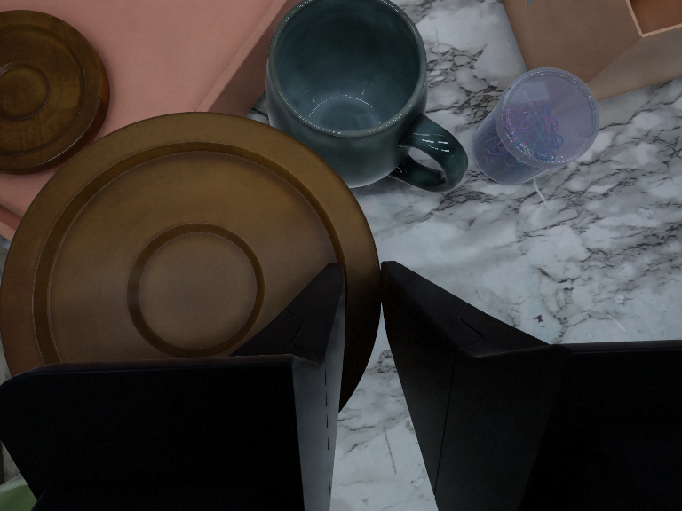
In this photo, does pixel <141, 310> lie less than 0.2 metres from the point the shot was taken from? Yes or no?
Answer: Yes.
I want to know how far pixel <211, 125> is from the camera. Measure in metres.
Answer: 0.116 metres.
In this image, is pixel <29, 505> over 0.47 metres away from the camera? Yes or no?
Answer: No.
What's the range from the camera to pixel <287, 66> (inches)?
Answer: 9.4 inches.
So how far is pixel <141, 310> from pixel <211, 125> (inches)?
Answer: 2.4 inches.
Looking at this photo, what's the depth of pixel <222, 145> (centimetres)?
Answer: 11.6 centimetres.
